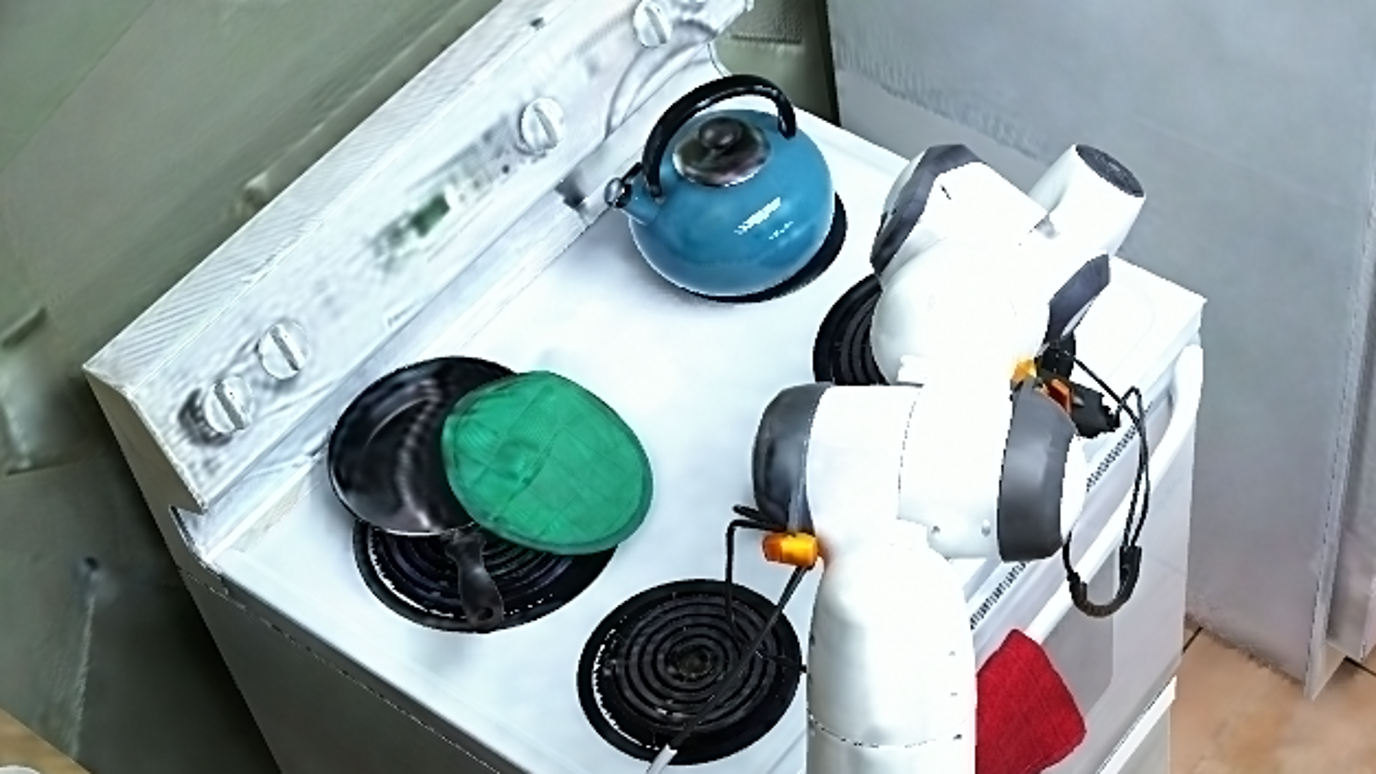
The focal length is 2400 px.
the blue kettle at (735, 222), width
I need it in feet. Just the number.
0.6

